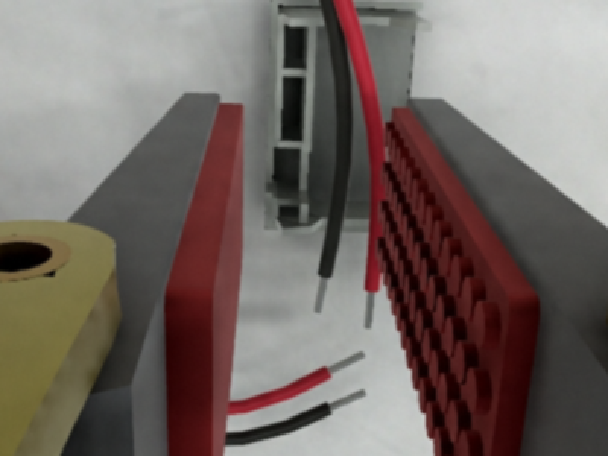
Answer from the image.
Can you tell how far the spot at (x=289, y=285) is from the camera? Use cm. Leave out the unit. 16.0
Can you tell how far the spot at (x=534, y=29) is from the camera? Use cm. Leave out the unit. 14.4
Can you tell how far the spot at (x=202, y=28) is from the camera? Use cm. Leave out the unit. 14.2
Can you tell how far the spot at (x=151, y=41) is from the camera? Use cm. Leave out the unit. 14.2
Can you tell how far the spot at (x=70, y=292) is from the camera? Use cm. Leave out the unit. 3.8
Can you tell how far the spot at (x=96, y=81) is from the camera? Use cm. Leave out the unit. 14.4
